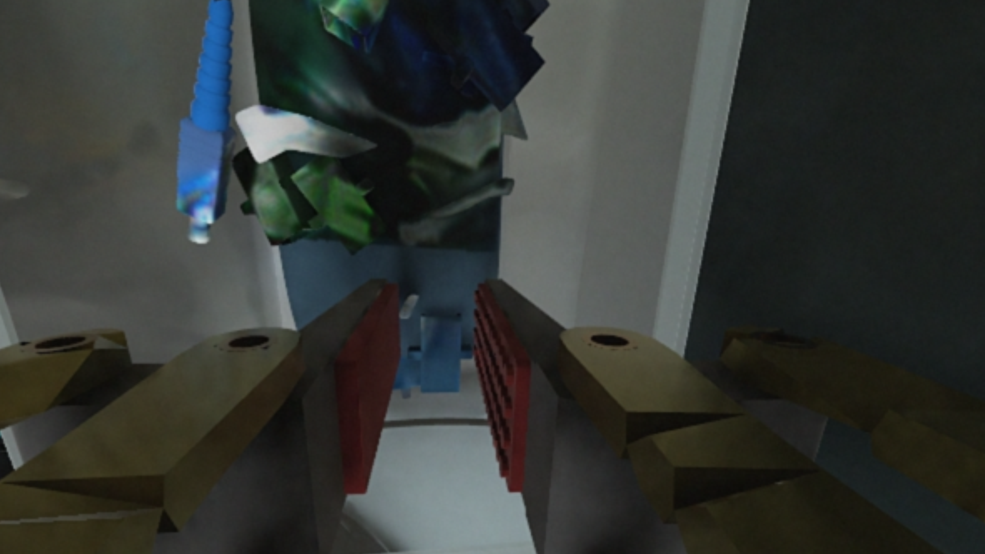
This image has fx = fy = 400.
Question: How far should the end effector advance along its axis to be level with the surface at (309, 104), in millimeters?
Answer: About 22 millimeters.

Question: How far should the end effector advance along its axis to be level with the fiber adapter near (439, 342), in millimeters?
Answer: About 16 millimeters.

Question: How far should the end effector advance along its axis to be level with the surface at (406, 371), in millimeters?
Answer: About 25 millimeters.

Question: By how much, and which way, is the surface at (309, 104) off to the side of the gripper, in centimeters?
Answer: 3.5 centimeters left.

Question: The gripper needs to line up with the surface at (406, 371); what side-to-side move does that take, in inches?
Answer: 0.4 inches left.

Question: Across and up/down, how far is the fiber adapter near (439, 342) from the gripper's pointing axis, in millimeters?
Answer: 1 millimeter right and 11 millimeters down.

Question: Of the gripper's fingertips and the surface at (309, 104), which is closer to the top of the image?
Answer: The surface at (309, 104) is nearer the top of the image than the gripper's fingertips.

